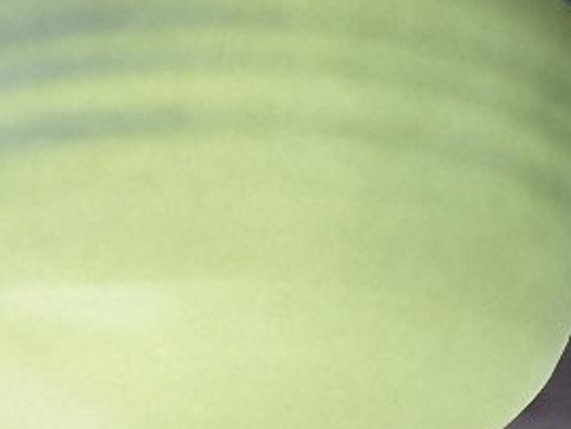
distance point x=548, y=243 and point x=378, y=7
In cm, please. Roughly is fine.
4
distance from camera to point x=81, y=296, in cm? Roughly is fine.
17
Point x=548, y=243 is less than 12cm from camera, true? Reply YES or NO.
NO
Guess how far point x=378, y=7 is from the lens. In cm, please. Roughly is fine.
17
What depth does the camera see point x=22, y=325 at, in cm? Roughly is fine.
17
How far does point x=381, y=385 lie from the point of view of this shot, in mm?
185
